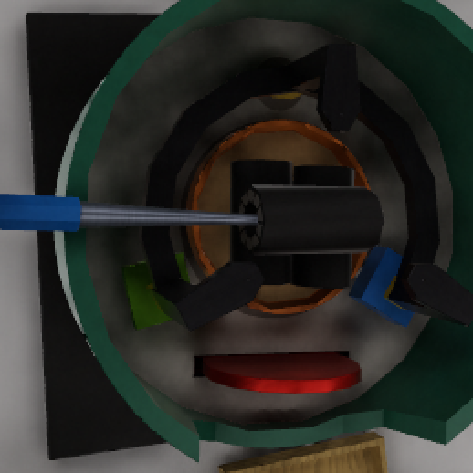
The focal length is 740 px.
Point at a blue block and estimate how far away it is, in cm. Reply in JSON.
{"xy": [378, 258], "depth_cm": 29.9}
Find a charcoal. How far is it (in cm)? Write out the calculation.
Position in the image: (276, 207)
Opposite edges: (310, 186), (310, 253)
Size in the image = 253 - 186 = 67 px
True size: about 2.3 cm
Distance = focal length * true size / size in the image = 740 * 2.3 / 67 = 25.4 cm
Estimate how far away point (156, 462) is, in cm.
33.3
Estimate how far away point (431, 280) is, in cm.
25.1
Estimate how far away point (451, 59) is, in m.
0.276
